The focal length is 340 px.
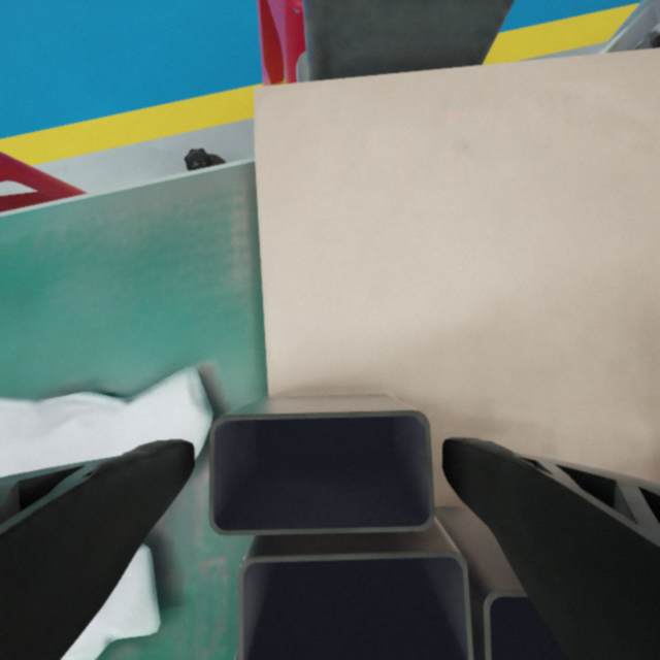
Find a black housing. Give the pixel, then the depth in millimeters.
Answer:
(312, 447), 130 millimeters

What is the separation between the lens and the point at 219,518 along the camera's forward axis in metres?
0.085

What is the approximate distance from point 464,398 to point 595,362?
55 millimetres

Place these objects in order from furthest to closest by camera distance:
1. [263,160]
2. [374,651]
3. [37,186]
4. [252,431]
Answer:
[37,186]
[263,160]
[252,431]
[374,651]

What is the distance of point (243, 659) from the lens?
80 millimetres

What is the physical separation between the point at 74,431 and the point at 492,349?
0.162m

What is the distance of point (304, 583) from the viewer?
0.115 m

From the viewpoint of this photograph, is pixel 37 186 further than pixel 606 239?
Yes

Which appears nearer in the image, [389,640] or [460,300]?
[389,640]

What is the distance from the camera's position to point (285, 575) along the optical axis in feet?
0.390

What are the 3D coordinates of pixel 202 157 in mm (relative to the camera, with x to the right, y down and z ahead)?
(-305, -414, 819)

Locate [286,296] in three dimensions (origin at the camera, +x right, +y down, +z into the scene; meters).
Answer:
(-0.018, -0.014, 0.139)

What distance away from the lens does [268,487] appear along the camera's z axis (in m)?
0.111

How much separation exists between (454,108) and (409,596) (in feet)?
0.608

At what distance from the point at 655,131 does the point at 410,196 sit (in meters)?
0.109

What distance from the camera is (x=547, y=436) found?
0.133 meters

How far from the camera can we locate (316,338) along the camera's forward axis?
0.450 ft

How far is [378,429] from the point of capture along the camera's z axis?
13.1 centimetres
